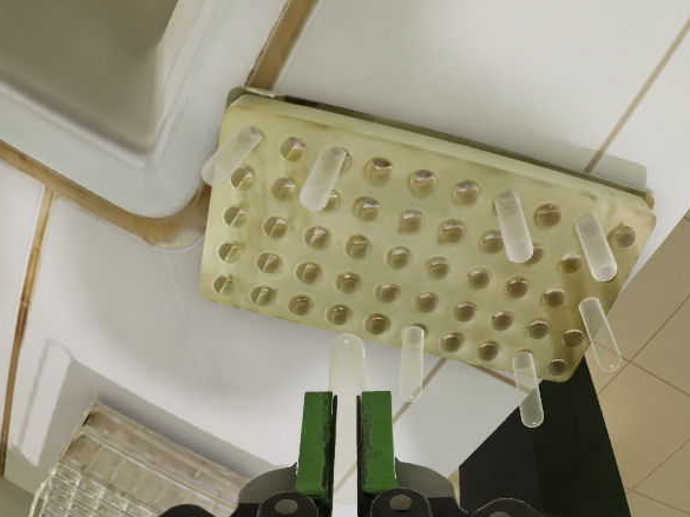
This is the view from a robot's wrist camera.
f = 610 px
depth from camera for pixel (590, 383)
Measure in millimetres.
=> 765
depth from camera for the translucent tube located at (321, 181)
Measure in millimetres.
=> 239
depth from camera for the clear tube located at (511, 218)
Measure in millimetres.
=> 250
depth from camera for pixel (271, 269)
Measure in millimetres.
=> 321
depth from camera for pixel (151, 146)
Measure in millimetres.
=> 327
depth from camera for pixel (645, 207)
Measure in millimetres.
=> 276
